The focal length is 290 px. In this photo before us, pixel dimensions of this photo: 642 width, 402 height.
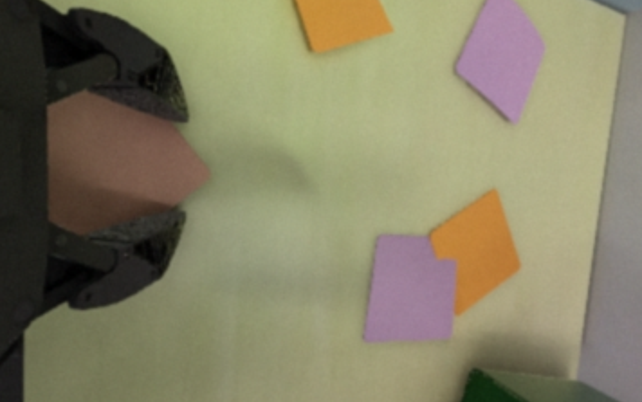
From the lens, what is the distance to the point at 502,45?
12.03 inches

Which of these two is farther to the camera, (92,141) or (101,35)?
(92,141)

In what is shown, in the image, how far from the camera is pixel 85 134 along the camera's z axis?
152mm

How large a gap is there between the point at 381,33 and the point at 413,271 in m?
0.209

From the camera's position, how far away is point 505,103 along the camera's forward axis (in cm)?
31.6

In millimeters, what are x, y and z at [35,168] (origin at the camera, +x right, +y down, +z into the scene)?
(-66, -8, 57)

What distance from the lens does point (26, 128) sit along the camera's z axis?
54 millimetres

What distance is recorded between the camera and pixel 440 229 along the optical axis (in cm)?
29.9

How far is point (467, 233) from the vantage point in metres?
0.317

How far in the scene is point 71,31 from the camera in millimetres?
81

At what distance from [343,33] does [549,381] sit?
1.419 ft

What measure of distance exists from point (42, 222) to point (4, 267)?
12mm

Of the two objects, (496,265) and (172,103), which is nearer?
(172,103)

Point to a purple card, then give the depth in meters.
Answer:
(424, 296), 0.295 meters

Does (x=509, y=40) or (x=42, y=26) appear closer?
(x=42, y=26)

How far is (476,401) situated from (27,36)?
0.419 meters

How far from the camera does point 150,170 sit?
0.171 m

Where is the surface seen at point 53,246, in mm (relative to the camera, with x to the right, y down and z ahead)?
(-82, 14, 77)
